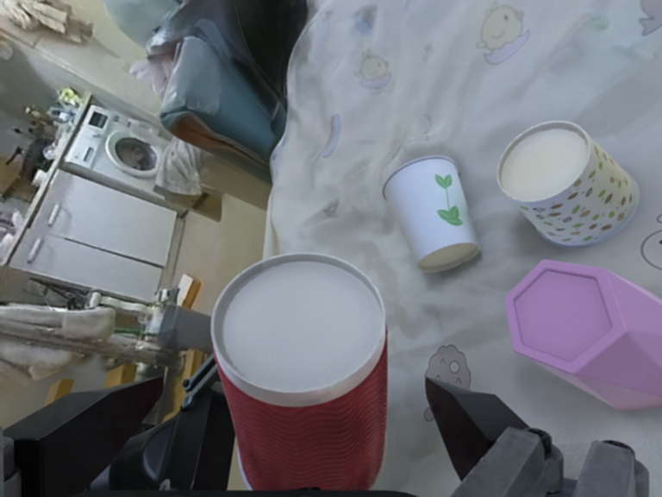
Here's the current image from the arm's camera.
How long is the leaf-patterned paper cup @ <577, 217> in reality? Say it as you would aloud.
ninety-two millimetres
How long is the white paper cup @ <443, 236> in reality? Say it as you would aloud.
one hundred two millimetres
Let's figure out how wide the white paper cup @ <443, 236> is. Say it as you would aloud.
sixty millimetres
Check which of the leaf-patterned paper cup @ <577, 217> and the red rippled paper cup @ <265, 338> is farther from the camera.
the leaf-patterned paper cup
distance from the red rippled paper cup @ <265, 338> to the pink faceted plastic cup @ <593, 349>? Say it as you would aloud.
one hundred thirty-four millimetres
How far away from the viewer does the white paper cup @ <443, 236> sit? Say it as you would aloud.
two hundred ninety-four millimetres
